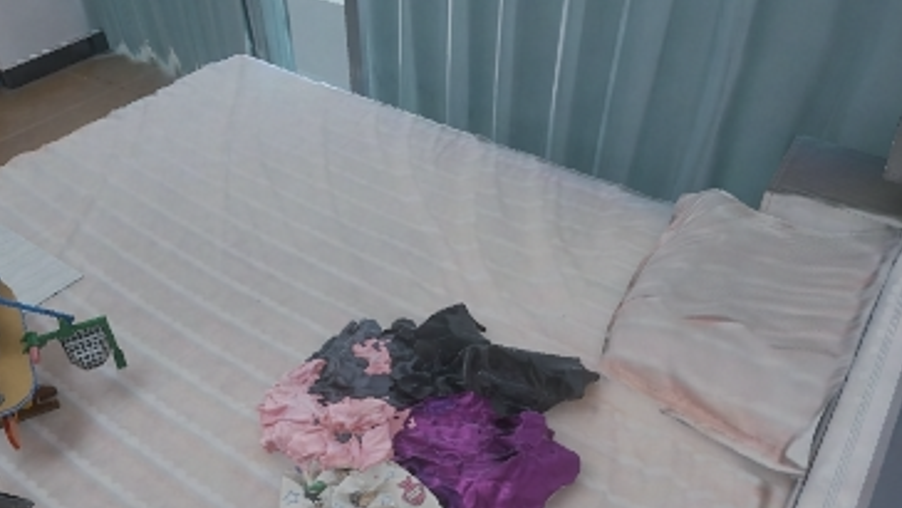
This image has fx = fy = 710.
1. What is the width of the pale pink pillow?
About 41 cm, judging by the image.
2. What depth does the camera see the hull at?
Roughly 115 cm from the viewpoint.
3. Range to the purple satin garment at pixel <496, 469>?
The depth is 108 cm.
4. Give me the depth of the dark grey garment at pixel <355, 372>.
Somewhere near 123 cm.
5. Judging from the image, how far is the purple satin garment at pixel <496, 469> from the dark garment at pixel <447, 372>?
23 cm or so.
